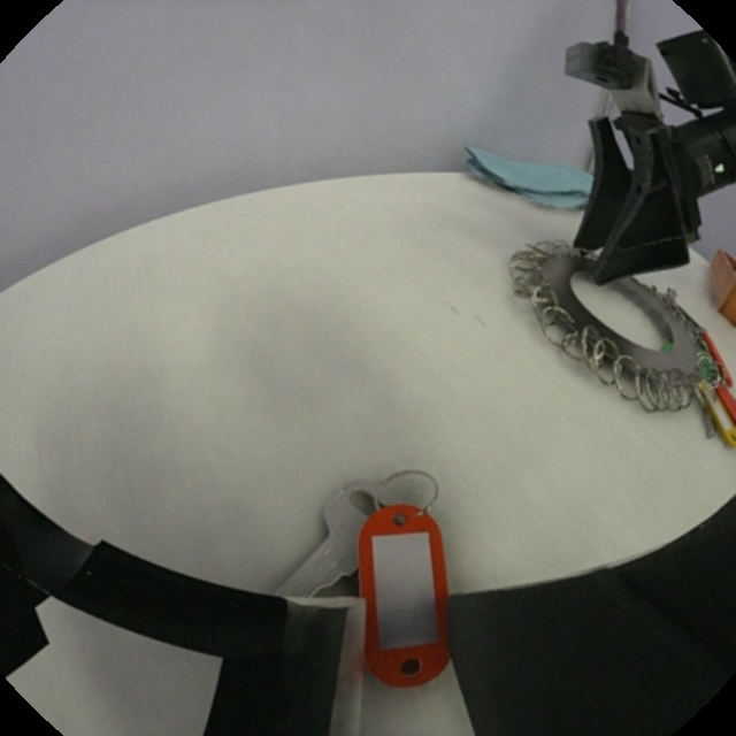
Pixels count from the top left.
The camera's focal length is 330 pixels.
How far is the light blue folded cloth located at <553, 192> from me, looking through this camera? Reply in plain English.

About 36 cm from the camera.

If I'm looking through this camera, how far away is the grey keyring located at <554, 283>? Reply in plain English.

The grey keyring located at <554, 283> sits about 18 cm away.

Please give distance of point <205, 386> from the grey keyring located at <554, 283>. Reply in plain English.

About 20 cm.

What's the camera's distance to point <53, 414>? Reply in plain English.

Approximately 10 cm.

Is the separation between point <240, 219> and the camera under 11 cm? (yes/no)

No.

What's the depth of point <331, 447> in this frame? Reply in plain English.

Roughly 10 cm from the viewpoint.

Looking at this photo, what's the depth of point <628, 457>? Reply in plain English.

The camera is 10 cm from point <628, 457>.

Give the depth of point <205, 386> relative to the camera. Reply in plain English.

It's about 11 cm away.

